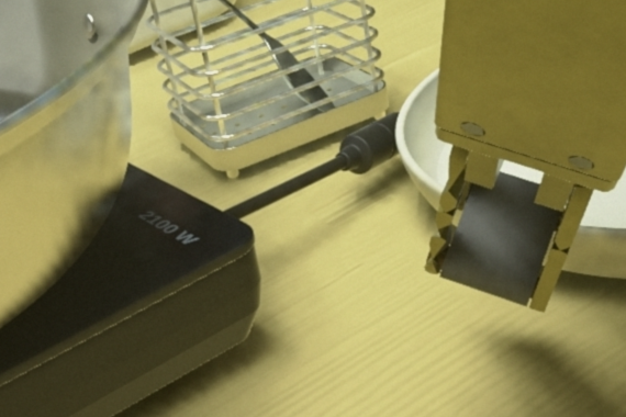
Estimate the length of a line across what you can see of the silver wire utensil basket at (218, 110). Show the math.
True span ≈ 9.9 cm
Opposite edges: (163, 58), (370, 5)
Span in the image = √((370 - 163)² + (58 - 5)²) = 214 px
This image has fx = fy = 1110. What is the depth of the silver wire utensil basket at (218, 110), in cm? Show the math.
Depth = focal length · true span / span in the image = 1110 · 9.9 / 214 = 51.4 cm
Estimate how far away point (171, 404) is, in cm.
38.4
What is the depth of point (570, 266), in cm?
38.2
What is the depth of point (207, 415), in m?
0.375
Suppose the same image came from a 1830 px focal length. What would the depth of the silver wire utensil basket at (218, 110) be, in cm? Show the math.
Depth = focal length · true span / span in the image = 1830 · 9.9 / 214 = 84.7 cm
